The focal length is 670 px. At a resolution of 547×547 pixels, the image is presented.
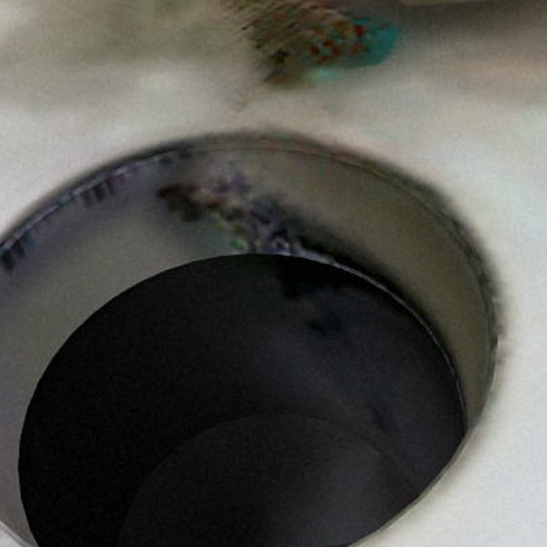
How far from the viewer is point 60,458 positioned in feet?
0.296

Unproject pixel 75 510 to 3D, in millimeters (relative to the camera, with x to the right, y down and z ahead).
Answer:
(-29, 35, 94)

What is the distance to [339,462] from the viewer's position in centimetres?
11.9

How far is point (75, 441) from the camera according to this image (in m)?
0.094

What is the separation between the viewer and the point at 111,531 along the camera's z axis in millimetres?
109

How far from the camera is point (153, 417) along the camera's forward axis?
113mm

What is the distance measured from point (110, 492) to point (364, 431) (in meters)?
0.045

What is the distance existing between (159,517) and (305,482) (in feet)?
0.087

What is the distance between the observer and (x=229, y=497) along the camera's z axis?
4.56 inches

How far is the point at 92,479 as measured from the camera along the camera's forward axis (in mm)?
101

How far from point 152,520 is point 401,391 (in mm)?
50

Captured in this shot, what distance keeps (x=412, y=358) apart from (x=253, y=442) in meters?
0.043

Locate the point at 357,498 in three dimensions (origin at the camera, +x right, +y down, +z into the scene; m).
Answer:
(0.014, 0.039, 0.114)

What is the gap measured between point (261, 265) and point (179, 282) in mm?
12

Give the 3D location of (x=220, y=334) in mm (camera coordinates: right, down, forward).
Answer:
(-9, 10, 107)

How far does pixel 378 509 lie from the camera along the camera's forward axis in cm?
11.2

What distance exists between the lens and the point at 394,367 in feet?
0.320
